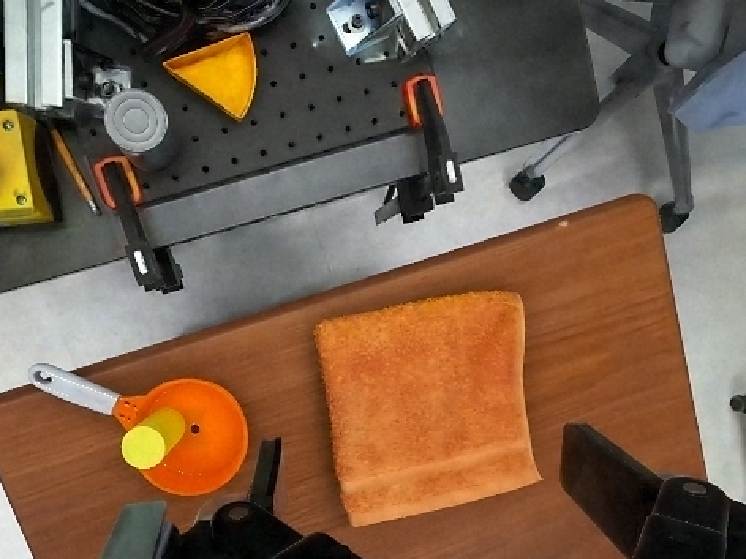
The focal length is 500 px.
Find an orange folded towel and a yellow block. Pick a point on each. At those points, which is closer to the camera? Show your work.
Orange folded towel: pixel (425, 409), depth ≈ 40.1 cm
Yellow block: pixel (144, 436), depth ≈ 33.7 cm
Depths: 33.7 < 40.1
Answer: yellow block
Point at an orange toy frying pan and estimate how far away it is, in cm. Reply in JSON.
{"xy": [218, 447], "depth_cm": 40.0}
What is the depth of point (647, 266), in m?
0.446
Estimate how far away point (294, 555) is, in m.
0.089
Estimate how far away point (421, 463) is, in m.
0.409
